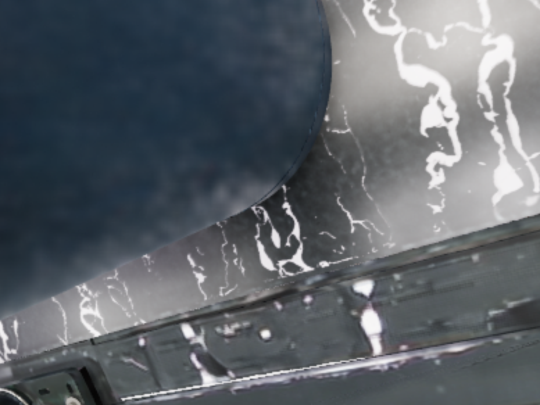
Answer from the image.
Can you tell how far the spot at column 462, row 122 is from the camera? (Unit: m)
Close to 0.267 m.
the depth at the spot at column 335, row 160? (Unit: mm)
Around 300 mm.
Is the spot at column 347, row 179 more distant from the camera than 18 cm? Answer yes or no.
Yes.
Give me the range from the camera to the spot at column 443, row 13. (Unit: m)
Looks like 0.263 m.
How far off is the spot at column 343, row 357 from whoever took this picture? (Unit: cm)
32.3 cm, roughly.
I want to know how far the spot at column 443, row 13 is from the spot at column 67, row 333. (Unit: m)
Best guess: 0.427 m.
